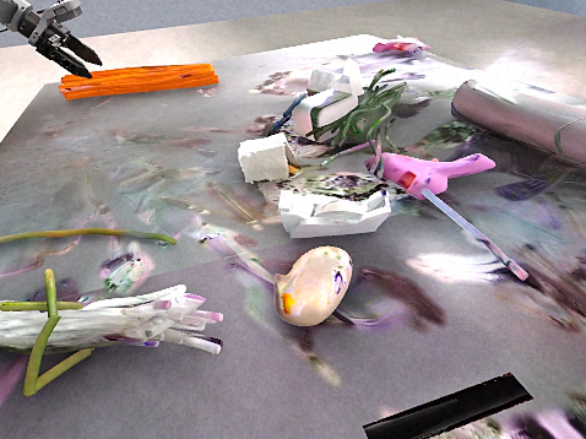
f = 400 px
how wide is the white block at pixel (253,155), more than 38 millimeters? -> yes
Which object has the greater depth, the white plastic holder at pixel (319,212) or the long cylinder roll at pixel (513,117)? -> the long cylinder roll
How far from the camera would you say the white block at pixel (253,155) is? -> 490 millimeters
